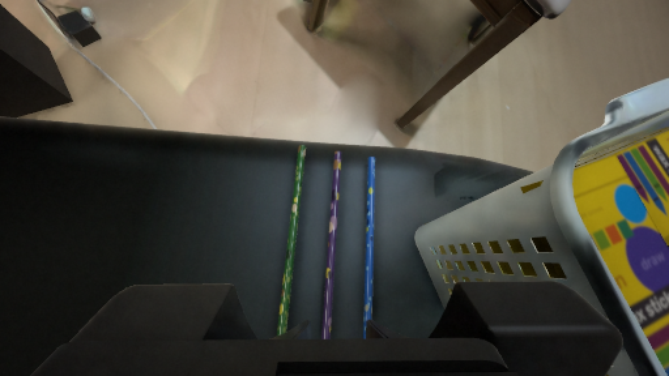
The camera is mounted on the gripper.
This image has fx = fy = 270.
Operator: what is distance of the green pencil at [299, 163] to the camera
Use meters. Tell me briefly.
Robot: Roughly 0.25 m.
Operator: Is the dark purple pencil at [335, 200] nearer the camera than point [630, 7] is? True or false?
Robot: true
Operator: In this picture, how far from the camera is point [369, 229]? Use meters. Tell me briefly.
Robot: The camera is 0.25 m from point [369, 229].
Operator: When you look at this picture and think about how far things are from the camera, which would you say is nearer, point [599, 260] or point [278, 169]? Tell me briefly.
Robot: Point [599, 260] is closer to the camera.
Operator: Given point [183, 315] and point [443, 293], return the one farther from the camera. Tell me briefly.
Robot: Point [443, 293], it's more distant.
